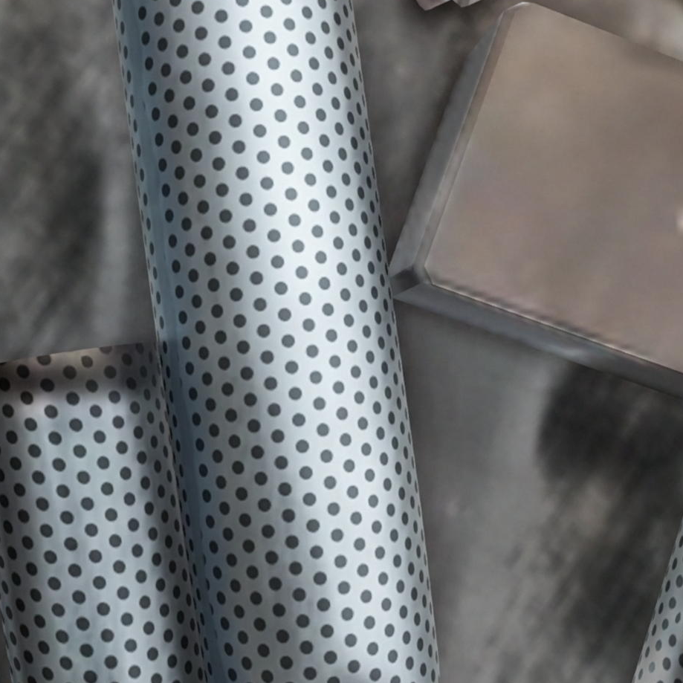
Question: How far does the camera sit from pixel (x=151, y=533) (centimetres)? No need to be exact. Format: JSON
Answer: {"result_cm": 22}

Question: Range to pixel (x=154, y=304) (centimetres)? No need to be exact. Format: JSON
Answer: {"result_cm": 22}

Question: What's the range from the camera to pixel (x=392, y=450) (centimetres)? No need to be exact. Format: JSON
Answer: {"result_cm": 22}

Question: How far into the scene is pixel (x=204, y=680), counting from the camera (centimetres)? No need to be exact. Format: JSON
Answer: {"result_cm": 23}

Question: Find the depth of the silver perforated metal tube seen at (x=296, y=128). Use centimetres. No need to be exact. Format: JSON
Answer: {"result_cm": 21}

Question: Judging from the image, how far is pixel (x=154, y=304) from the silver perforated metal tube seen at (x=296, y=128) (centimetres)? No need to be exact. Format: JSON
Answer: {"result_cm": 5}

